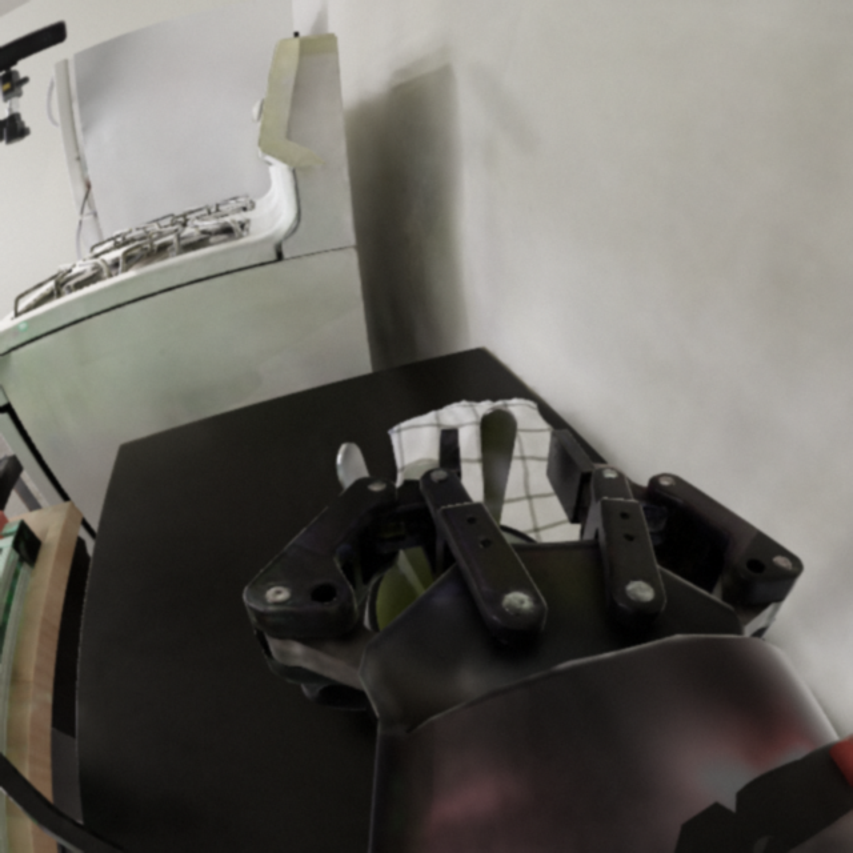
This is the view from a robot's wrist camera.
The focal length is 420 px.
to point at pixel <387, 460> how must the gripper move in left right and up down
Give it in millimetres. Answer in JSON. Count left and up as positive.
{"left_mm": 72, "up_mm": -107}
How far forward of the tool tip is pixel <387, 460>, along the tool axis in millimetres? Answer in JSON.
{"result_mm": 202}
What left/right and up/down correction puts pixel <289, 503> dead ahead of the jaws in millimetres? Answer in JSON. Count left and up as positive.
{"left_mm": 156, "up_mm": -126}
